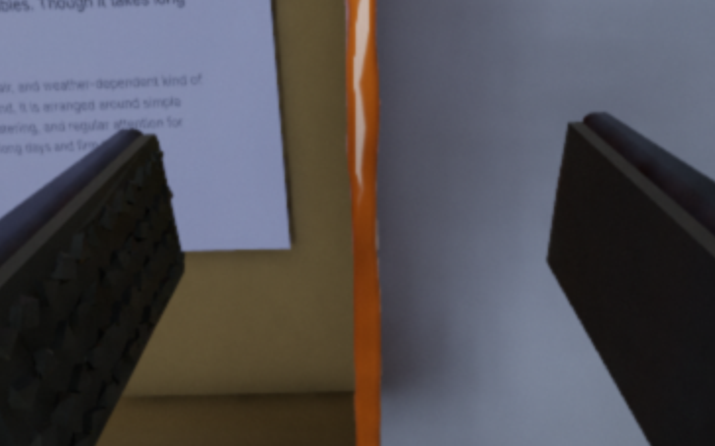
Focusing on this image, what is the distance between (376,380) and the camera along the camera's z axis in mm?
121

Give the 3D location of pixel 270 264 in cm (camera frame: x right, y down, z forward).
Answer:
(-4.1, 1.9, 26.0)

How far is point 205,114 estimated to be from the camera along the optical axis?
0.23 meters

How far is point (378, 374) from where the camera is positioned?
12.1cm

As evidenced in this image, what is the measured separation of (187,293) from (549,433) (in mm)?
207

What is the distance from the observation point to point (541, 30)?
9.45 inches

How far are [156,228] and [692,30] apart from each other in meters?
0.24

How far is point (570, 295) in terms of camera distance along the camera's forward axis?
8.5 cm

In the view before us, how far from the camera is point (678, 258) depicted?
0.183ft

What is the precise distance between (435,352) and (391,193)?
0.09 meters

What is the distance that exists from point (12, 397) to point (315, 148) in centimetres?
20.1

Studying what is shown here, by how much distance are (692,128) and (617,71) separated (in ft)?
0.14

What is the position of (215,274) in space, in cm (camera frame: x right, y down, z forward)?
(-6.7, 2.4, 26.1)

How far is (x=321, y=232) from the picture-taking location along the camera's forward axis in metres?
0.26

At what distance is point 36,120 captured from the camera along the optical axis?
0.23m

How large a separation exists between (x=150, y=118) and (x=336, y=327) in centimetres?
12.7

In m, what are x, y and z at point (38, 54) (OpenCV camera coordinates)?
(-0.128, -0.067, 0.227)

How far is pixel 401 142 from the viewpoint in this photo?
10.04 inches
